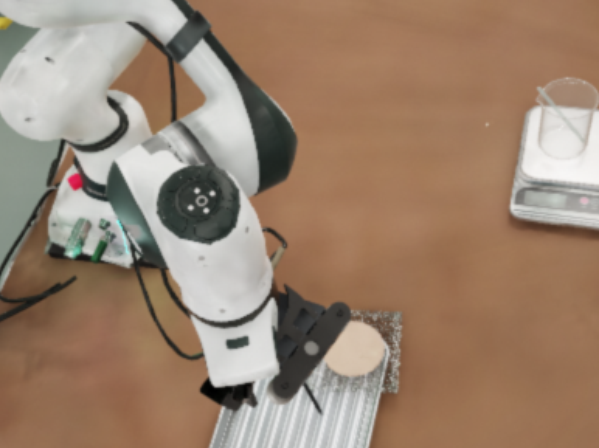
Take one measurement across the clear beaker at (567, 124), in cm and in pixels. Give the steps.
True size ≈ 11.5 cm
Endpoints: (567, 77), (567, 159)
Size in pixels = 159 − 77 = 82 px
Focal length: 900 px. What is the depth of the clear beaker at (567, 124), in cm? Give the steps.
Distance from the camera = focal length × true size / size in pixels = 900 × 11.5 / 82 = 126.2 cm
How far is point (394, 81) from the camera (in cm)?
149.7
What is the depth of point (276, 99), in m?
1.525
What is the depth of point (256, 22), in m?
1.649
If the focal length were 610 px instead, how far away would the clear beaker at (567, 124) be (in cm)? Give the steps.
Distance from the camera = focal length × true size / size in pixels = 610 × 11.5 / 82 = 85.5 cm
